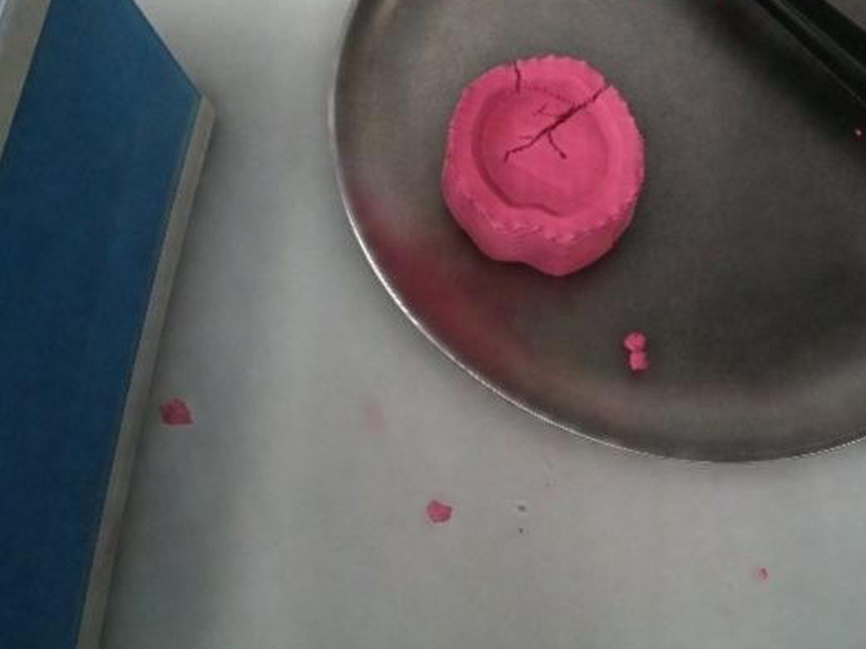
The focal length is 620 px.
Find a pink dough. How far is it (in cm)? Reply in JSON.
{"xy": [546, 241], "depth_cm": 19.9}
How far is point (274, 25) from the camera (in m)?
0.248
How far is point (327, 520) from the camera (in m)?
0.190
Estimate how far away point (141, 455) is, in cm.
19.3
